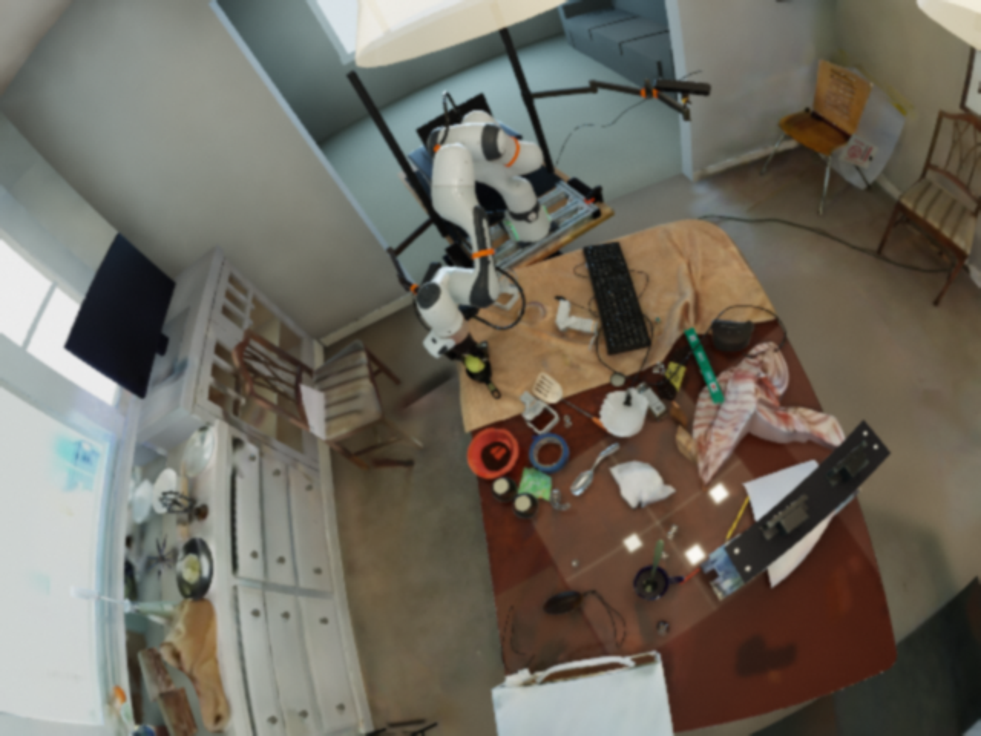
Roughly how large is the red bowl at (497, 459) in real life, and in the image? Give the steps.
Physical size ≈ 14.4 cm
Edges: (492, 428), (492, 478)
Size in the image = 478 − 428 = 50 px
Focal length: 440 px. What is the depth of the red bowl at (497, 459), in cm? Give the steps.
Depth = focal length × physical size ÷ size in the image = 440 × 14.4 ÷ 50 = 126.7 cm
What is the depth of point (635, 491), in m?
1.05
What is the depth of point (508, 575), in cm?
106.7
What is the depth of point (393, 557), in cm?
201.0
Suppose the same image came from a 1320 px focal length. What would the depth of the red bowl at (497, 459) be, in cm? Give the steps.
Depth = focal length × physical size ÷ size in the image = 1320 × 14.4 ÷ 50 = 380.2 cm
